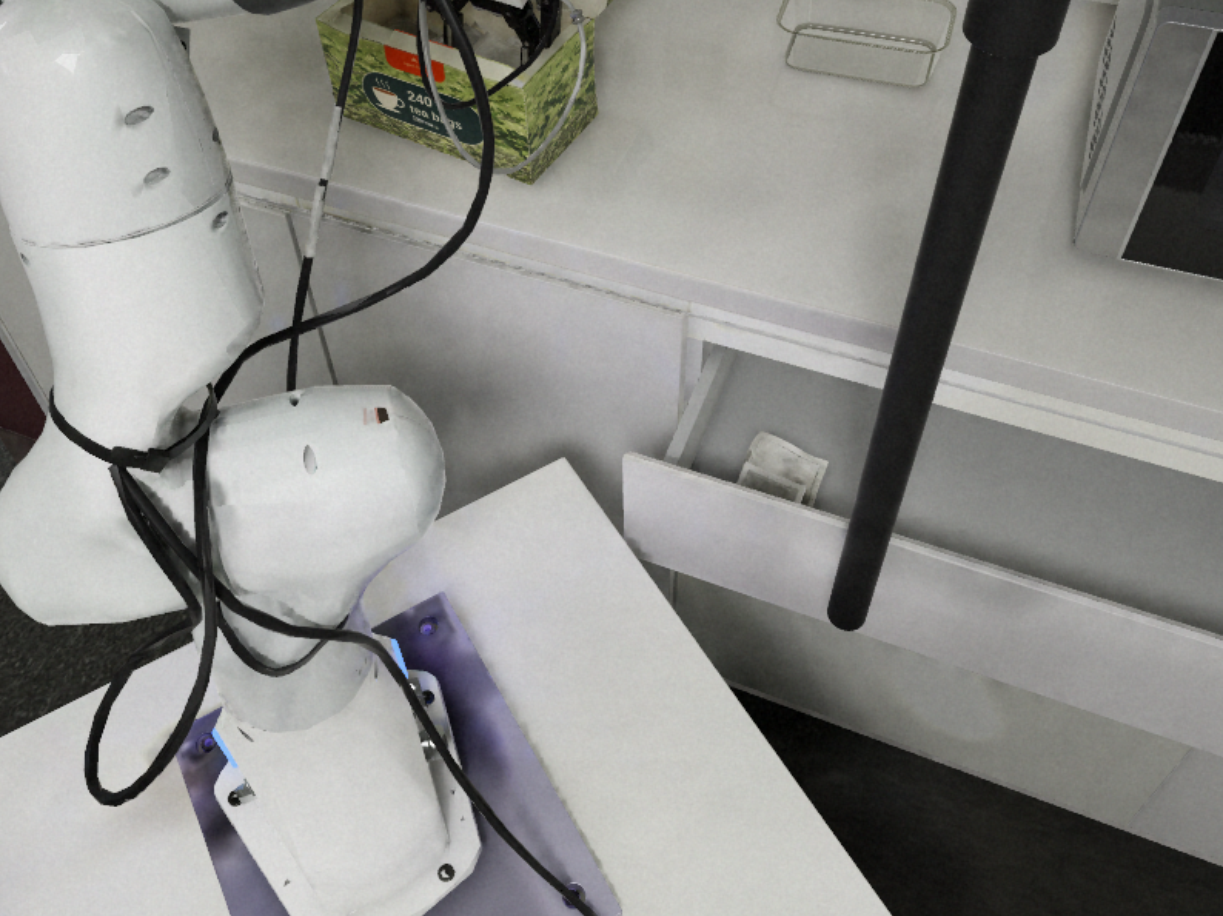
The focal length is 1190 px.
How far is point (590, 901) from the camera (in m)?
0.858
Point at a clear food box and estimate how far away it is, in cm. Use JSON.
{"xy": [835, 31], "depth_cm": 133.3}
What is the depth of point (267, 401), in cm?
68.1
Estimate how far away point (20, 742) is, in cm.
98.7
